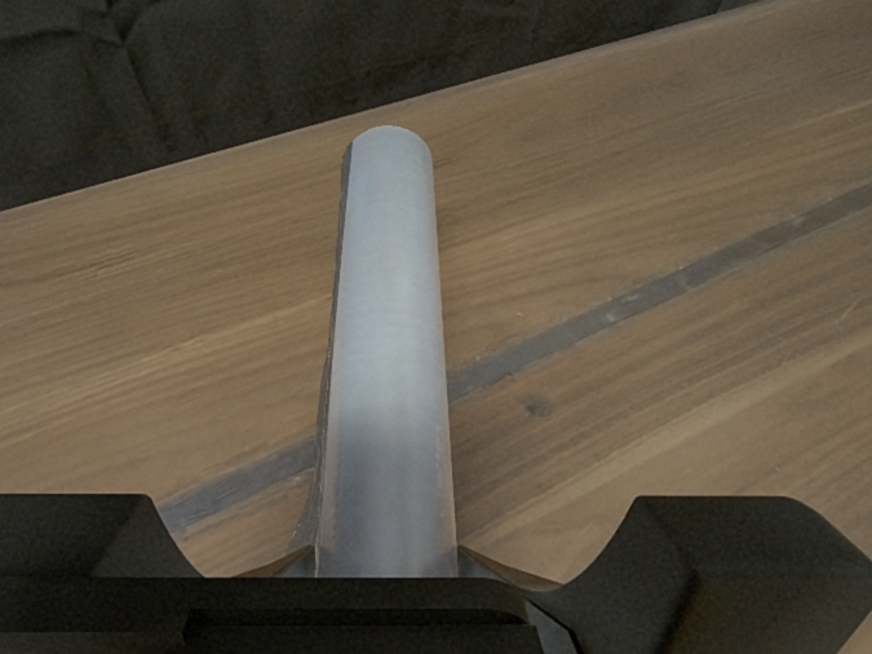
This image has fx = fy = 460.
Input: Is the point at <786, 396> at a distance of less than 10 centimetres from the tips of the gripper fingers? (Y/N)
Output: N
Input: Is the point at <350, 247> at a distance of less than 20 centimetres from the tips of the gripper fingers? (Y/N)
Output: Y
Input: Is the point at <477, 336> at a distance of less than 30 centimetres from the tips of the gripper fingers? (Y/N)
Output: Y
